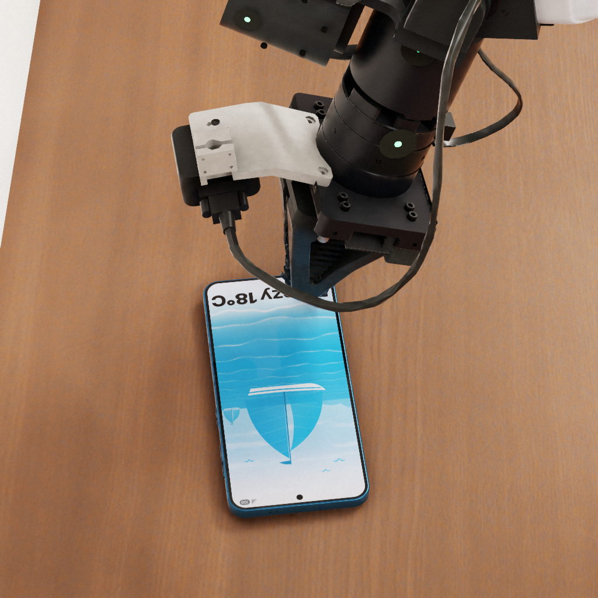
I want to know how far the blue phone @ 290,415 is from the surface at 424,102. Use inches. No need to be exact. 8 inches
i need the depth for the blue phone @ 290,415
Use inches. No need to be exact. 43 inches
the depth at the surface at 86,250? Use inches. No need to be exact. 46 inches
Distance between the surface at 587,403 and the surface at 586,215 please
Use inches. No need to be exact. 5 inches
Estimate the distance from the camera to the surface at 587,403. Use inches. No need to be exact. 43 inches
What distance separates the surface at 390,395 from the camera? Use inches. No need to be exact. 43 inches
